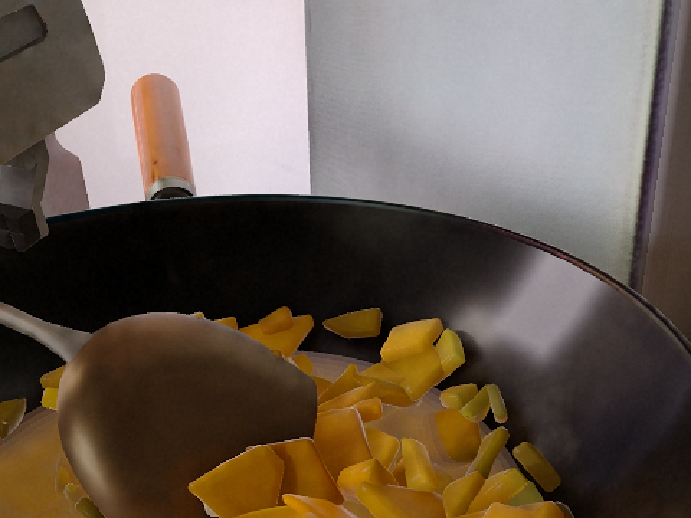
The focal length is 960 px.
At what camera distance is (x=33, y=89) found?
39.6cm

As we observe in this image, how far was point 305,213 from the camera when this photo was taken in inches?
19.46

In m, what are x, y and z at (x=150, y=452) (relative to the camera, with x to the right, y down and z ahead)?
(-0.073, 0.072, 0.361)

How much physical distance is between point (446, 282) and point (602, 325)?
0.297 feet

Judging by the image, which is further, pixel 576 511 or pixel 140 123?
pixel 140 123

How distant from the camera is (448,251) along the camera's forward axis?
18.31 inches

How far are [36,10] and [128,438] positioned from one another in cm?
17.5

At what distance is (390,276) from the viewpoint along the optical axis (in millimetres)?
477

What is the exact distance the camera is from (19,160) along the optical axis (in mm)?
410

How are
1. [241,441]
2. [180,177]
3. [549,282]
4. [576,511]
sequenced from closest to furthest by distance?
[576,511], [241,441], [549,282], [180,177]

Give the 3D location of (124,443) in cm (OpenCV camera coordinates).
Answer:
(-8.2, 6.9, 35.9)

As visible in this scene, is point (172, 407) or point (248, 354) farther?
point (248, 354)

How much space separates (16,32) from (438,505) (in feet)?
0.81

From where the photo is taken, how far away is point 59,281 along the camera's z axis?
471 millimetres

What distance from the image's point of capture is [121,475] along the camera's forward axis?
1.168ft

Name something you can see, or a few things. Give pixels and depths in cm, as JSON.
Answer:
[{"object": "pumpkin slice", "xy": [413, 334], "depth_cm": 44.6}]

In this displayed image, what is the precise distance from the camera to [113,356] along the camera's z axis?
37.1 cm

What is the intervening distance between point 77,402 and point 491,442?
16.1 cm
